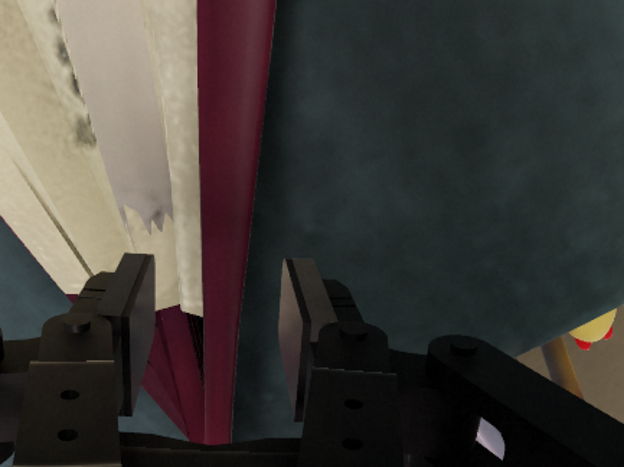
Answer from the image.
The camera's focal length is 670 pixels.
the spot at [140, 82] depth from viewpoint = 18.8 centimeters
distance from camera to the spot at [585, 185] = 22.7 centimeters
depth reading for the spot at [91, 133] = 22.1 centimeters
the spot at [297, 229] z distance from camera = 24.1 centimeters
the spot at [333, 111] distance from lens = 21.6 centimeters
more distant: the spot at [558, 156] or the spot at [128, 104] = the spot at [558, 156]
